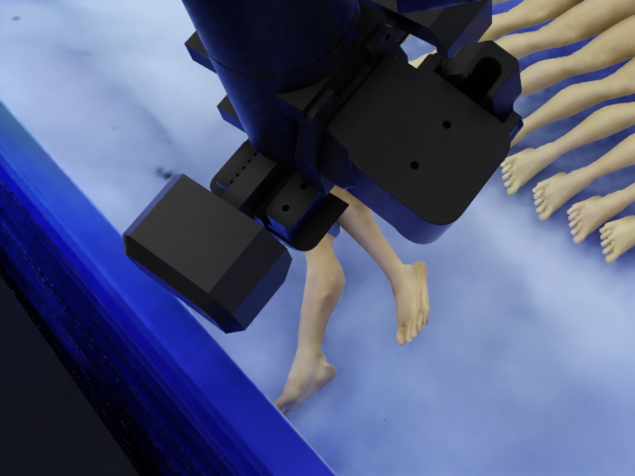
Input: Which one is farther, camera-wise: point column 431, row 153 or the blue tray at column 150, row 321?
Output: the blue tray at column 150, row 321
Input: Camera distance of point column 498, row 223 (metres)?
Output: 0.496m
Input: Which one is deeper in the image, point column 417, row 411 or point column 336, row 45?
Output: point column 417, row 411
